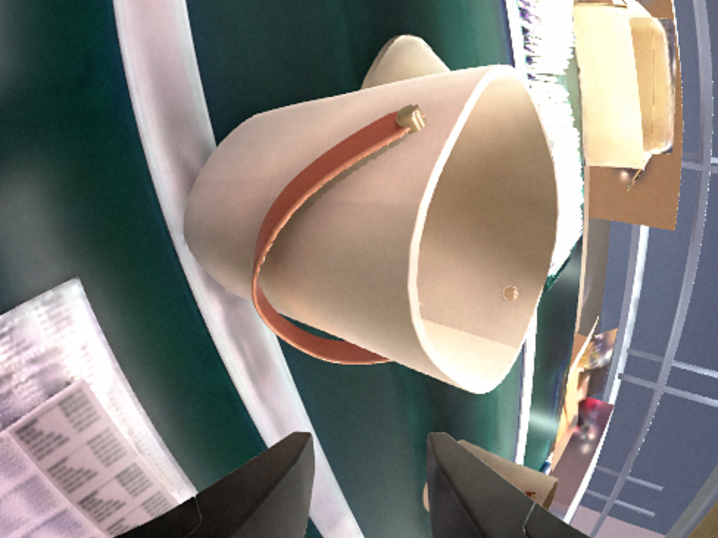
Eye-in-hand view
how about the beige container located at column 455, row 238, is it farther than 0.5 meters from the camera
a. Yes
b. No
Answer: b
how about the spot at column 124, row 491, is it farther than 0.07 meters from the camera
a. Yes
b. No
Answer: a
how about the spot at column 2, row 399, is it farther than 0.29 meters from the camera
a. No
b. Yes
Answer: a
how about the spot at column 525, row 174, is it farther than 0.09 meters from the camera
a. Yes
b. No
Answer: a
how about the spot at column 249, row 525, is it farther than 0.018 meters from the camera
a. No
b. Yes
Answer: b
